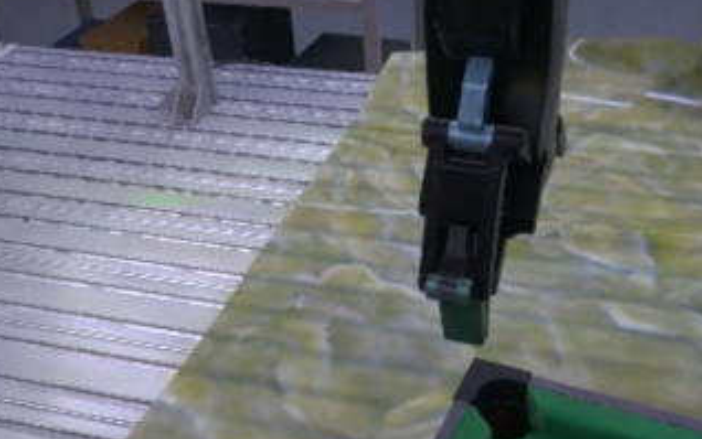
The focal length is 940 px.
In this photo, of the spot at pixel (173, 34) and the spot at pixel (45, 60), the one closer to the camera is the spot at pixel (173, 34).
Seen from the camera, the spot at pixel (129, 380) lies at a depth of 70.6 cm.
From the camera's viewpoint, the farther of the spot at pixel (168, 221) and the spot at pixel (16, 111) is the spot at pixel (16, 111).
In camera coordinates, the spot at pixel (239, 71) has a depth of 116.9 cm.
The estimated depth of the spot at pixel (142, 67) from the camera is 120.1 cm.
